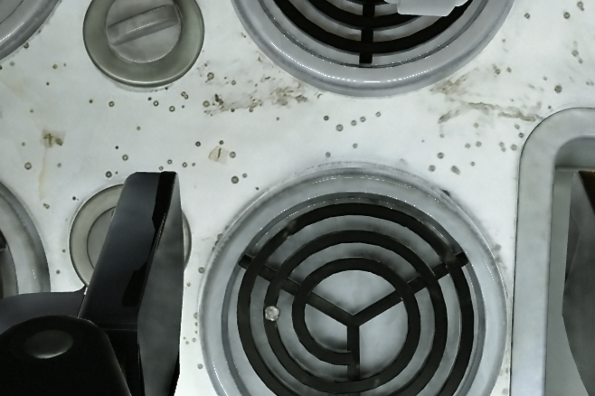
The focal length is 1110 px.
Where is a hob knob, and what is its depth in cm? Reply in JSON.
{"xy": [138, 25], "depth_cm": 48.0}
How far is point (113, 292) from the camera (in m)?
0.115
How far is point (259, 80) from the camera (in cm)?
49.9
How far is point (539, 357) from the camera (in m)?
0.486
